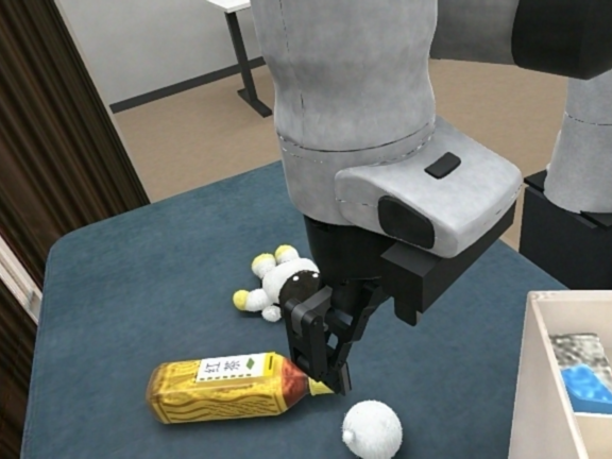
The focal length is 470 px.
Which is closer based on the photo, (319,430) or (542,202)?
(319,430)

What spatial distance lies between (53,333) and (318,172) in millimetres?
662

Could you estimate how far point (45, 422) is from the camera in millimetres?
594

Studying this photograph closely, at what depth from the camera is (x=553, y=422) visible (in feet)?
0.824

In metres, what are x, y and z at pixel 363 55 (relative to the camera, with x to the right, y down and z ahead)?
(0.025, -0.074, 0.198)

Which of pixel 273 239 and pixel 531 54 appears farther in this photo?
pixel 273 239

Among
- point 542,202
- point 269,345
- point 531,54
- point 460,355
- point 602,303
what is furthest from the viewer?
point 542,202

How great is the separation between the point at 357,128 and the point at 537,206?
26.63 inches

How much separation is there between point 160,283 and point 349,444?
0.443 meters

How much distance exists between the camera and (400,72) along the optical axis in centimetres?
21.1

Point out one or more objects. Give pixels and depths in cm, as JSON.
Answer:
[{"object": "tea bottle", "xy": [176, 402], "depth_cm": 52.1}, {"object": "white pompom", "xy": [374, 418], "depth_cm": 45.7}]

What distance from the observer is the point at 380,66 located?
20.4 centimetres

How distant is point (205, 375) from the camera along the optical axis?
0.531m

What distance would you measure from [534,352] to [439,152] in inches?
5.52

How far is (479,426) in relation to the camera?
48.4 centimetres

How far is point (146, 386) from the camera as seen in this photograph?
61.0 cm

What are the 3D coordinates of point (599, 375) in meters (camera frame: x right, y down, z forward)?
(0.168, 0.083, 0.268)

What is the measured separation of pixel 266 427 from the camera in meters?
0.529
